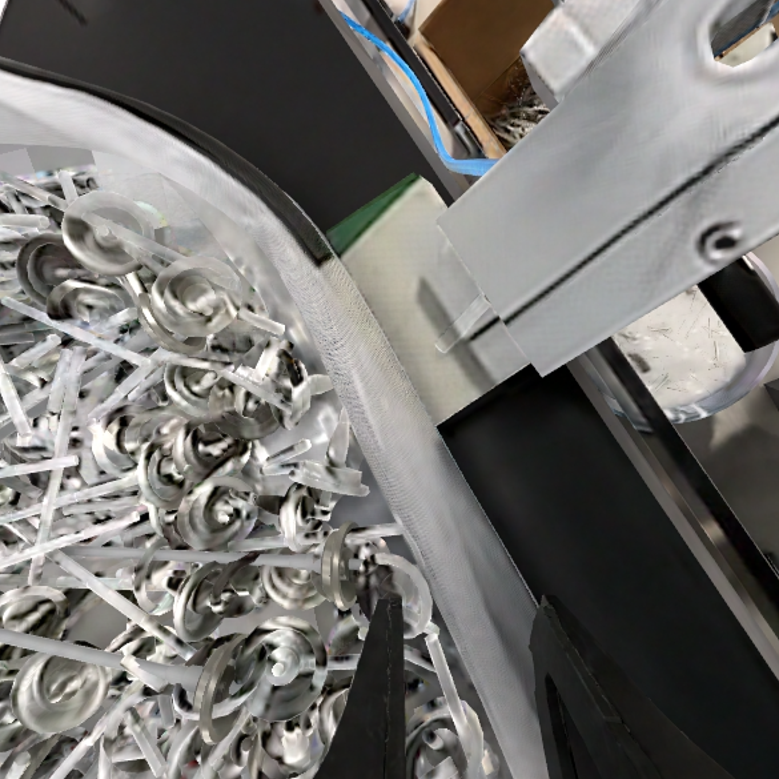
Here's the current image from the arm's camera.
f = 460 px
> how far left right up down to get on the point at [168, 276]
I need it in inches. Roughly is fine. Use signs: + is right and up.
(-4, +2)
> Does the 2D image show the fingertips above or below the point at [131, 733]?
above
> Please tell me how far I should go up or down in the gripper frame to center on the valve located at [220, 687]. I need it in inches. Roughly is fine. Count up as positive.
-3
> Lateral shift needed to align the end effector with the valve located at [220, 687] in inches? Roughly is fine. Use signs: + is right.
-3
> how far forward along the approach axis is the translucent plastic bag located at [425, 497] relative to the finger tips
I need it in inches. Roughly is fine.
2
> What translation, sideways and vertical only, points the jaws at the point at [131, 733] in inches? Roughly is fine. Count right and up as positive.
(-5, -4)
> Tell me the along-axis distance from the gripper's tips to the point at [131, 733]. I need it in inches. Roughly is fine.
1
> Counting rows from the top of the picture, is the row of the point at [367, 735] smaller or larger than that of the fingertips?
larger
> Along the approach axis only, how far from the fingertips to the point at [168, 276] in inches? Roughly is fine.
4
